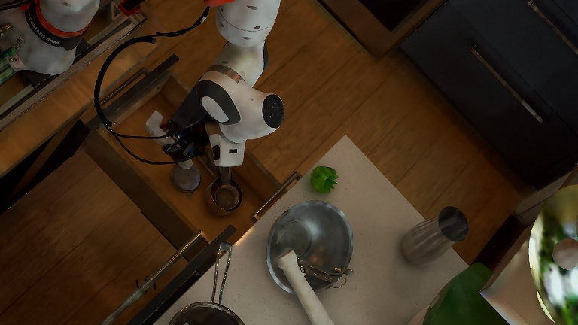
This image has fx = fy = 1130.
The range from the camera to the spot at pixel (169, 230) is 2.58 meters.
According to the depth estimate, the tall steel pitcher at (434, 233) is 2.38 meters from the camera.
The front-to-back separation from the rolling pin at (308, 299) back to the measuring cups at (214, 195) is 0.40 meters.
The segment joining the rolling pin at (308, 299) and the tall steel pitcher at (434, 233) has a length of 0.32 meters.
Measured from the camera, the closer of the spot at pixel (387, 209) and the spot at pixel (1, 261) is the spot at pixel (387, 209).
